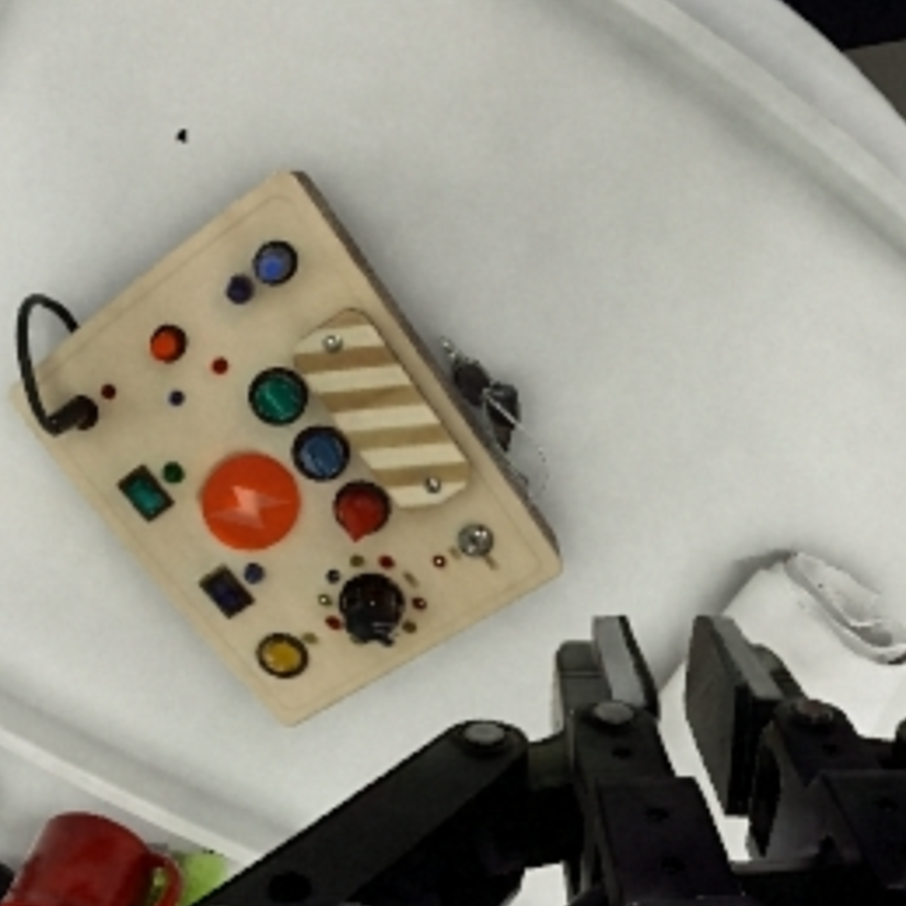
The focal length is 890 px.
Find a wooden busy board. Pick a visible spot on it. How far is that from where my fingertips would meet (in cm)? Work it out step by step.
Where the fingertips would meet: pixel (654, 663), depth ≈ 16.7 cm
Wooden busy board: pixel (253, 491), depth ≈ 34.7 cm
Ahead = object depth - fingertip depth = 34.7 - 16.7 = 18.0 cm
Right of the fingertips ≈ -12.5 cm
Down from the fingertips ≈ -4.2 cm
Total distance = √(ahead² + right² + down²) = √(18.0² + (-12.5)² + (-4.2)²) = 22.3 cm
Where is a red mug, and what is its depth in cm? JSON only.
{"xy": [54, 879], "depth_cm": 40.9}
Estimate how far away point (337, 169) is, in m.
0.325
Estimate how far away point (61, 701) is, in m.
0.425
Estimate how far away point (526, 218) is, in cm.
33.6
